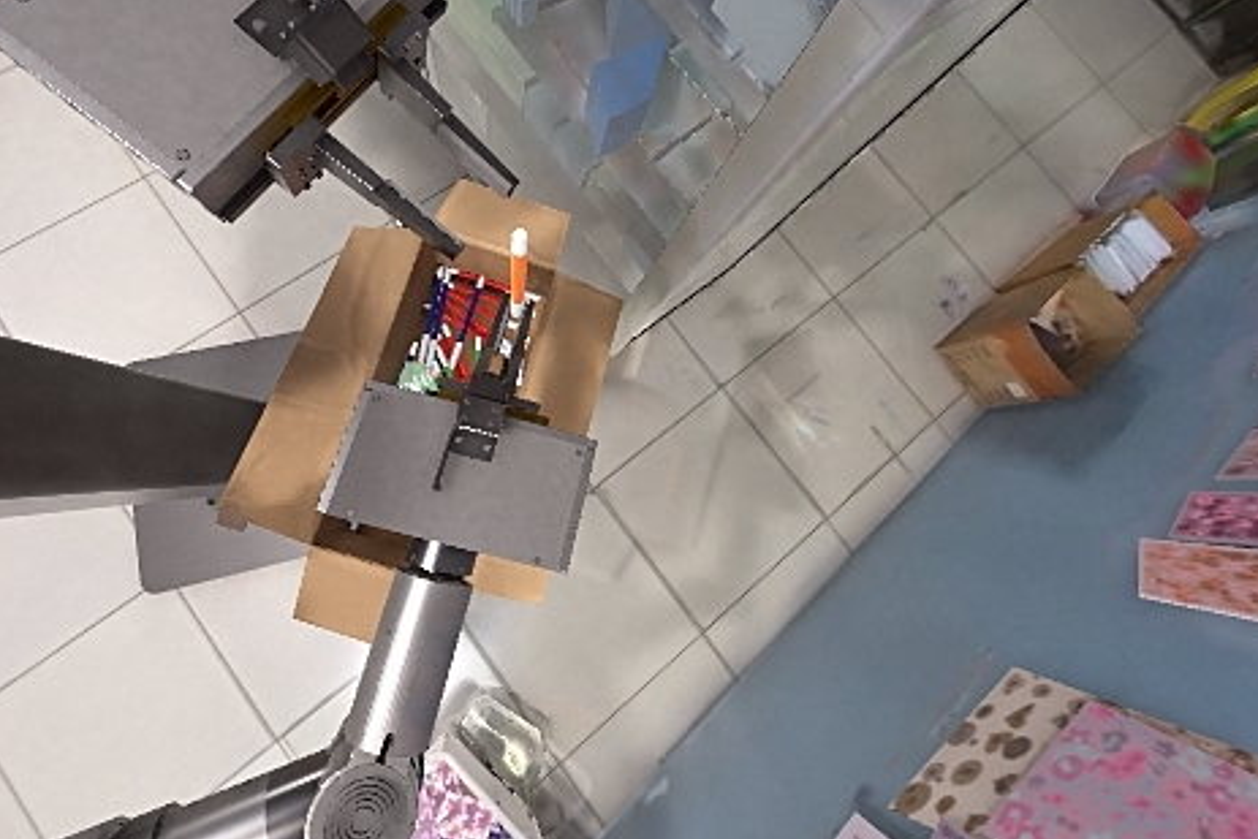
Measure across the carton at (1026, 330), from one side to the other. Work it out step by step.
Actual size ≈ 33.0 cm
Edge pixels: (991, 296), (1086, 390)
Apparent size = √((1086 - 991)² + (390 - 296)²) = 134 px
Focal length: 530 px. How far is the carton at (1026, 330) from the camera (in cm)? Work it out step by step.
Depth = focal length × actual size / apparent size = 530 × 33.0 / 134 = 130.5 cm
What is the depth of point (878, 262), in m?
1.46
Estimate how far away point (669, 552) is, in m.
1.24
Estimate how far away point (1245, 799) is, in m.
0.49
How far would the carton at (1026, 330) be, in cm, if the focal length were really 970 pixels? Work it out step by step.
Depth = focal length × actual size / apparent size = 970 × 33.0 / 134 = 238.9 cm
